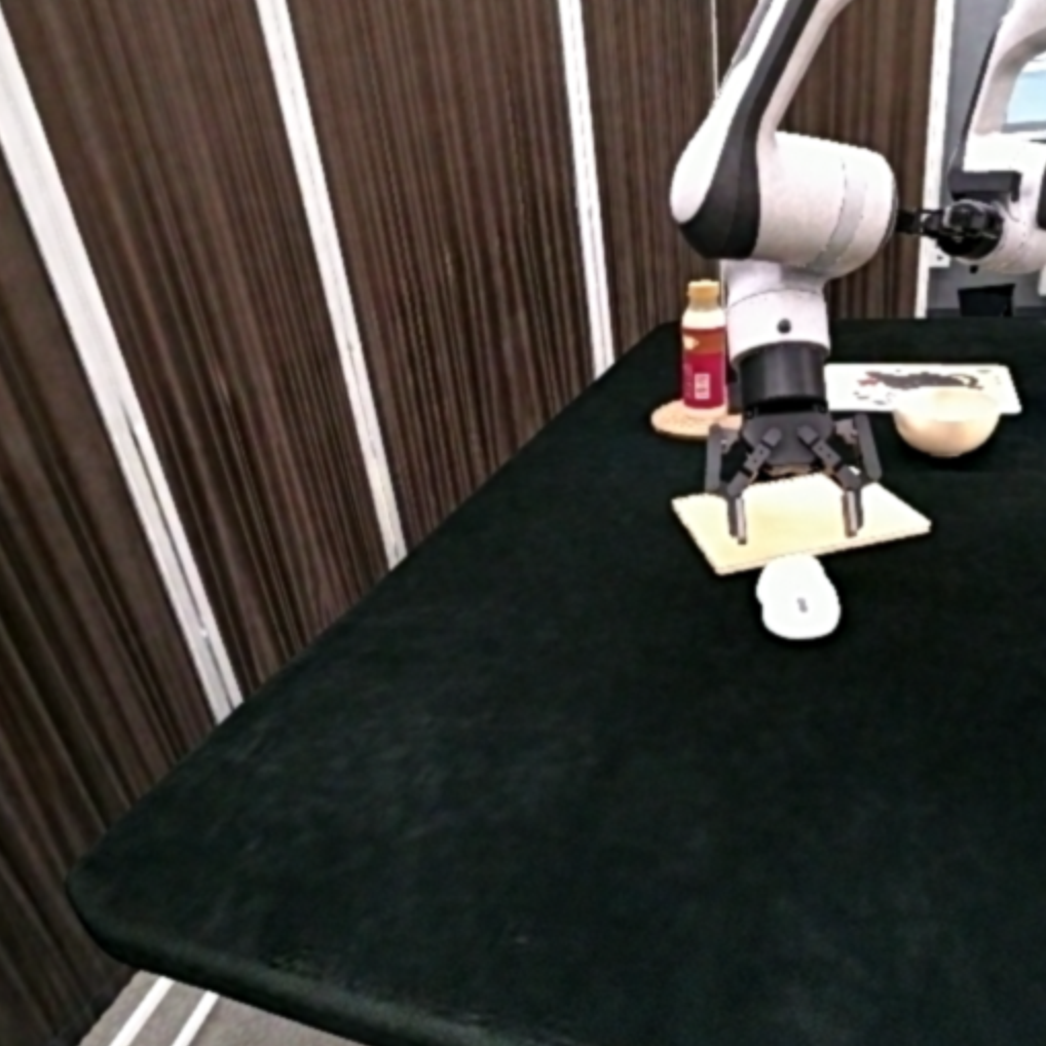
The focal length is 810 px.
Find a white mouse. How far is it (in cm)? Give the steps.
Pixel: (802, 607)
Opposite edges: (762, 606), (834, 588)
Size in pixels = sqrt((834 - 762)^2 + (606 - 588)^2) = 74 px
True size ≈ 6.0 cm
Distance from the camera = focal length * true size / size in pixels = 810 * 6.0 / 74 = 65.7 cm
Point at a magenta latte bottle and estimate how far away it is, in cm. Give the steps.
Pixel: (697, 372)
Opposite edges: (703, 298), (703, 418)
Size in pixels = 418 - 298 = 120 px
True size ≈ 15.6 cm
Distance from the camera = focal length * true size / size in pixels = 810 * 15.6 / 120 = 105.3 cm
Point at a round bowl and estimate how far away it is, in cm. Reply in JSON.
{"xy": [970, 420], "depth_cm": 87.4}
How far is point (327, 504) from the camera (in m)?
1.483
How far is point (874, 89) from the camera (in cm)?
189.2
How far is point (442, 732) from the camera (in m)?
0.572
